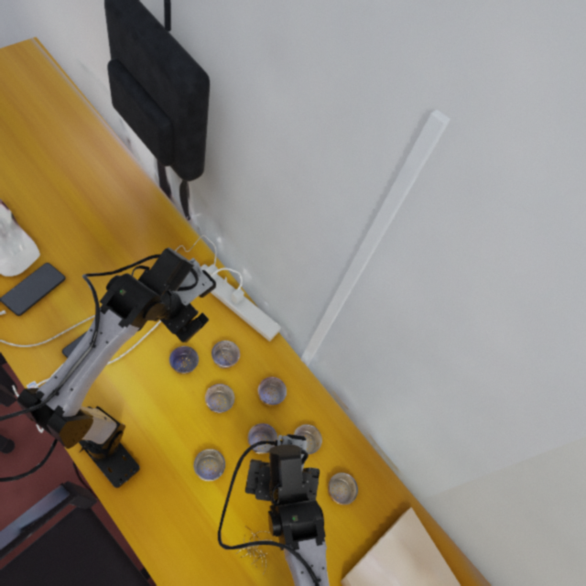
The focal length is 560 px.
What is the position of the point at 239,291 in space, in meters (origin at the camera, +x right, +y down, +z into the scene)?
(-0.145, -0.004, 1.508)

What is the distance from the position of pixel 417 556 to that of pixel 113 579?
792mm

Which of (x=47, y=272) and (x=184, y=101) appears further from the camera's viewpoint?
(x=47, y=272)

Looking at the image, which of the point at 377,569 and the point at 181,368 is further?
the point at 181,368

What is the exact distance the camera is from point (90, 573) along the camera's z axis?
57.29 inches

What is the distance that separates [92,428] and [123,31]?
0.845 m

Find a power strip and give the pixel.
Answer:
(228, 298)

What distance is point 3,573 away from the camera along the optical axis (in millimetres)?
1422

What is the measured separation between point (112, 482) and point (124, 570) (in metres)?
0.366

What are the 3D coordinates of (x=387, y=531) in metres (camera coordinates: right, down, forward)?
(0.225, 0.567, 1.323)

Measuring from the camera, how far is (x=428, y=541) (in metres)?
1.303

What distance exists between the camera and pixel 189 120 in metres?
1.215

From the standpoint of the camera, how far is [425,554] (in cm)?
128.9

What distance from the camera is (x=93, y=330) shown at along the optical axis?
903 millimetres

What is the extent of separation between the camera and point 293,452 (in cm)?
97.2

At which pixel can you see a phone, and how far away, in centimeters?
(40, 288), 147.2 centimeters

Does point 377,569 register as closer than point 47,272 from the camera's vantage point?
Yes

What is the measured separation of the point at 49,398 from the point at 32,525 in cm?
66.1

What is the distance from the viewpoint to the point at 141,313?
0.911m
